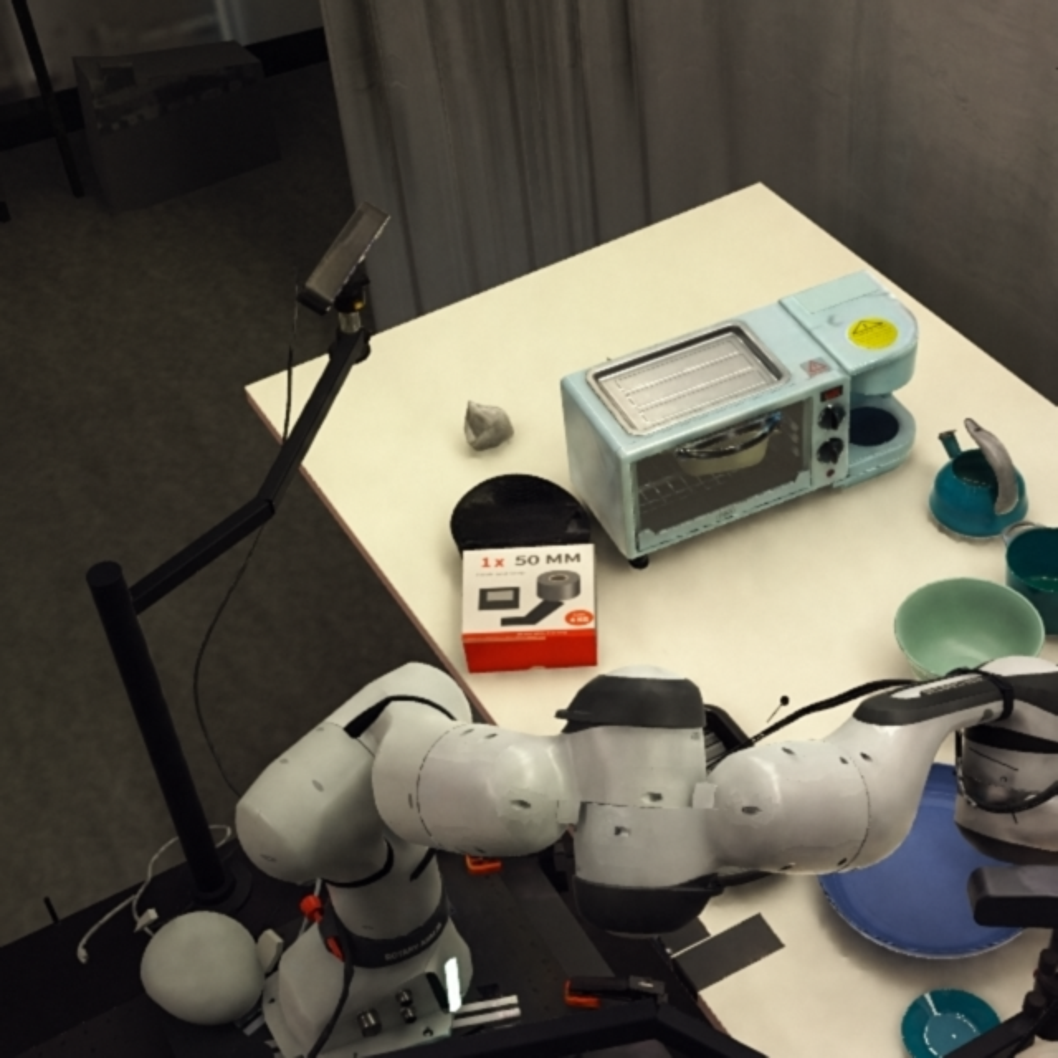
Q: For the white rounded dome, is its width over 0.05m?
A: yes
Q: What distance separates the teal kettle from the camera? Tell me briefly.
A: 2.26m, roughly.
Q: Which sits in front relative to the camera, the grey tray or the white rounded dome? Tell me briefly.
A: the white rounded dome
